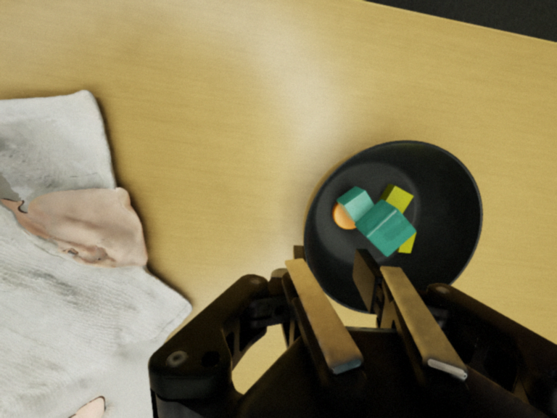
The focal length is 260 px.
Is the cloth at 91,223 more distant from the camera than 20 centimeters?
Yep.

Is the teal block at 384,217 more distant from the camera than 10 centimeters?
Yep.

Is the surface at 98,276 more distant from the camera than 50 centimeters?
Nope.

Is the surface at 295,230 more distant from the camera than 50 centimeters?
Nope.

